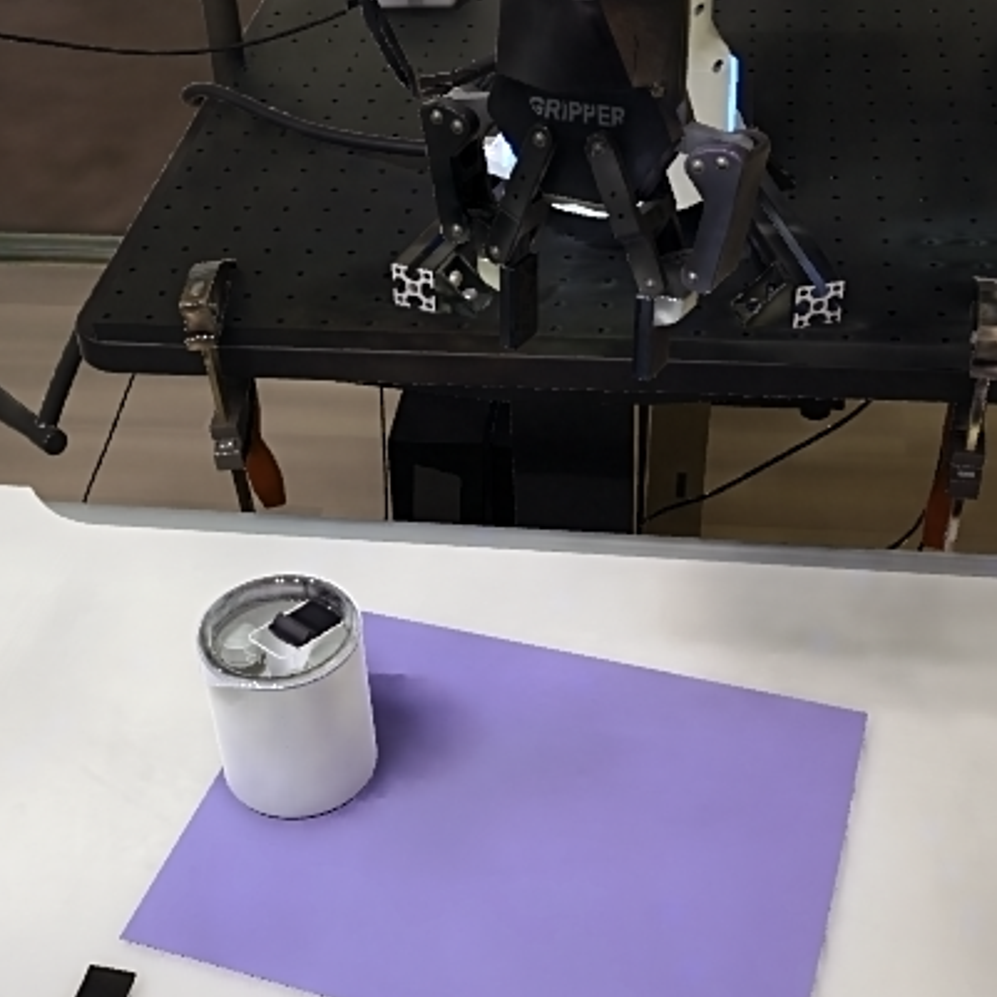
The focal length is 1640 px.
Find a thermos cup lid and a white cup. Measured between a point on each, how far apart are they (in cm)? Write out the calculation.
Thermos cup lid: pixel (257, 620), depth ≈ 85.3 cm
White cup: pixel (294, 776), depth ≈ 84.6 cm
Offset across the image ≈ 8.3 cm
Depth offset = 85.3 - 84.6 = 0.7 cm
Straight-line distance = √(offset across the image² + depth offset²) = √(8.3² + 0.7²) = 8.3 cm
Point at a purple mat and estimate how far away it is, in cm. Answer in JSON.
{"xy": [697, 888], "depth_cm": 81.6}
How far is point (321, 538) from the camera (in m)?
1.053
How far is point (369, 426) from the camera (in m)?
2.383
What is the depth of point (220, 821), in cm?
87.2
